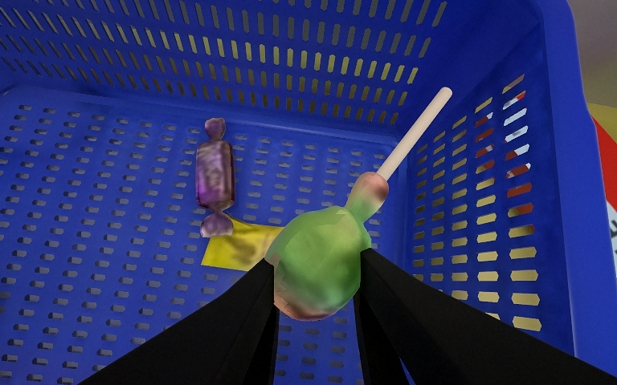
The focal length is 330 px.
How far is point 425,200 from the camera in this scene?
192 millimetres

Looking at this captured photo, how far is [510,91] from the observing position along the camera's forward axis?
14.3 cm

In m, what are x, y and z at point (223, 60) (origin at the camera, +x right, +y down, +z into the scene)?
(-0.048, -0.075, 0.186)

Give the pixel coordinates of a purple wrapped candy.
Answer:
[210, 164]

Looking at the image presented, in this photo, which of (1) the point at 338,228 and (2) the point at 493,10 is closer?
(1) the point at 338,228

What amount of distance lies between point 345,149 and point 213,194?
94 mm

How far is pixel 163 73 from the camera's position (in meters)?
0.199

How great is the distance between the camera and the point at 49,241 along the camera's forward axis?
19.8 centimetres

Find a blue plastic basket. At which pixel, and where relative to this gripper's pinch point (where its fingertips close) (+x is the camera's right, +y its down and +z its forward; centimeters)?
(87, 168), offset (-14.4, -3.7, 11.0)

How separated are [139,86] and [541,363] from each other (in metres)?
0.237

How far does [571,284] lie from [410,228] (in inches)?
4.04

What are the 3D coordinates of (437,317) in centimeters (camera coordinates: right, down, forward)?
(1.8, 1.8, 4.6)

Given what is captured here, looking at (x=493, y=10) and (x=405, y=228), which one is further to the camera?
(x=405, y=228)

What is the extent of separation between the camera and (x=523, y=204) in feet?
0.409

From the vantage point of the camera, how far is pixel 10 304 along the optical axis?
18.3 centimetres

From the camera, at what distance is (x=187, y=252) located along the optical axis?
19.8 centimetres

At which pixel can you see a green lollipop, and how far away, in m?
(324,286), 0.077 m

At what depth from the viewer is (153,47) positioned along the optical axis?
184 millimetres

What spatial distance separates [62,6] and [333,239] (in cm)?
19.1

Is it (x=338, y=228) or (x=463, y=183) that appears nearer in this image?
(x=338, y=228)
